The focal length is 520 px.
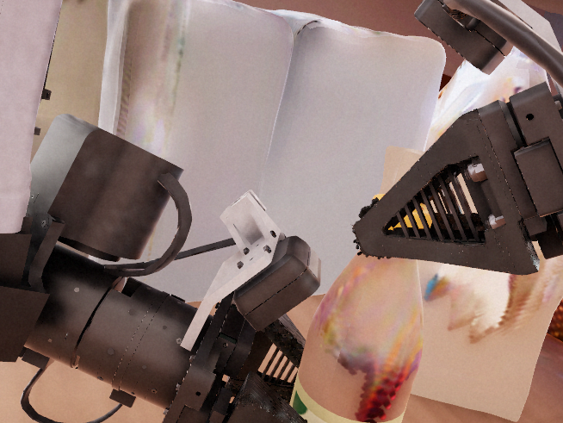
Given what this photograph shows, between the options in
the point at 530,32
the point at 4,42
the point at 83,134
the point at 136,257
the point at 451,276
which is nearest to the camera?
the point at 530,32

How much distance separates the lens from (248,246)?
0.931 ft

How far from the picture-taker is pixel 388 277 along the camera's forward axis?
0.843ft

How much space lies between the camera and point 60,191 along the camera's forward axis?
0.842 feet

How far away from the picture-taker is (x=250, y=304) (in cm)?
25.3

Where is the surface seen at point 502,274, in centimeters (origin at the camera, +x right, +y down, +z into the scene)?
(17.0, 4.8, 39.5)

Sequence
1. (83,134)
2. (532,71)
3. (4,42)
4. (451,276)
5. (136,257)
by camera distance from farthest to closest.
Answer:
(532,71) → (451,276) → (136,257) → (83,134) → (4,42)

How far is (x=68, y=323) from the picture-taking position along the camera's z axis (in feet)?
0.894

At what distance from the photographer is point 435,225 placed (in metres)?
0.225

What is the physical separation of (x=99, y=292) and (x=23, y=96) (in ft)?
0.359

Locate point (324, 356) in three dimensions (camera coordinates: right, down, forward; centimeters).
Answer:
(2.2, 7.4, 26.7)

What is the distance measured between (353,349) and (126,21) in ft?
0.998

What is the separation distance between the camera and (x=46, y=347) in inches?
10.93

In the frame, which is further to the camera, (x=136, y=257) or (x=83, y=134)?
(x=136, y=257)

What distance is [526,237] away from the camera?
0.663ft

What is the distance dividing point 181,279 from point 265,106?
176 mm

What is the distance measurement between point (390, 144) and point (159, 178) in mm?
312

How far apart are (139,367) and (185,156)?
0.212 metres

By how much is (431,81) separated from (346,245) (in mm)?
193

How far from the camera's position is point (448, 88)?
572 millimetres

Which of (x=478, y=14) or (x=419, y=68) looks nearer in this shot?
(x=478, y=14)

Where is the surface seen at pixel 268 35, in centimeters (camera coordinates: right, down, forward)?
(-1.1, -14.7, 43.3)

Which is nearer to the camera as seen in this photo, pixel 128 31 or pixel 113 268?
pixel 113 268
